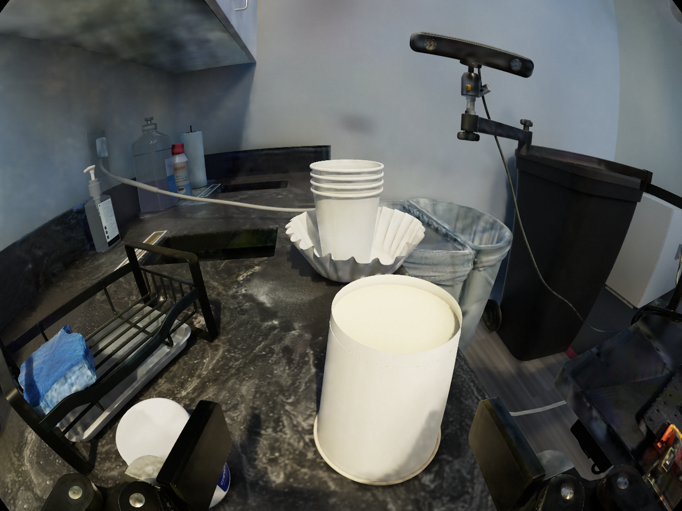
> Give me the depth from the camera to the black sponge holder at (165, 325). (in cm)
19.0 centimeters
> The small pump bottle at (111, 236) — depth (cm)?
44.9 centimeters
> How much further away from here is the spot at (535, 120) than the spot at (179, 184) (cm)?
38.3 centimeters
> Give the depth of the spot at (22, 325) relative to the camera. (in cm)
22.0 centimeters
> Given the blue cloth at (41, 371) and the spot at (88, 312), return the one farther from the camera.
the spot at (88, 312)
